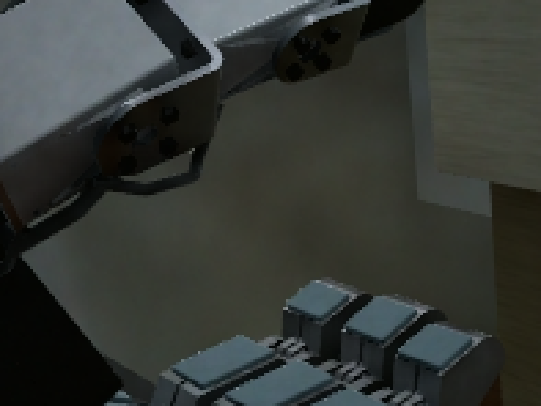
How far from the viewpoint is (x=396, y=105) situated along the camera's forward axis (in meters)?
1.644

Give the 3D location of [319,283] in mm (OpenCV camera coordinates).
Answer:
(18, 30, 452)

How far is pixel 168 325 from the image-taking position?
4.952 feet

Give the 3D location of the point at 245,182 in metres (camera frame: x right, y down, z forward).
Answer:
(-0.031, -0.026, 1.536)

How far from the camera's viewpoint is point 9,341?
11.59 inches

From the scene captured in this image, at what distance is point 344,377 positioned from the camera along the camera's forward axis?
0.417m

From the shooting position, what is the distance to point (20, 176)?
246 mm

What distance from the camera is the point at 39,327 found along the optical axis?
0.978 ft

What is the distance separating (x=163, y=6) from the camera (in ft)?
0.867

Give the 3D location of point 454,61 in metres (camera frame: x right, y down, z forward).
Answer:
(0.084, -0.065, 0.559)

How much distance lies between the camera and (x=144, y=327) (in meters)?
1.492

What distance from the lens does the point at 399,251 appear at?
5.528 ft
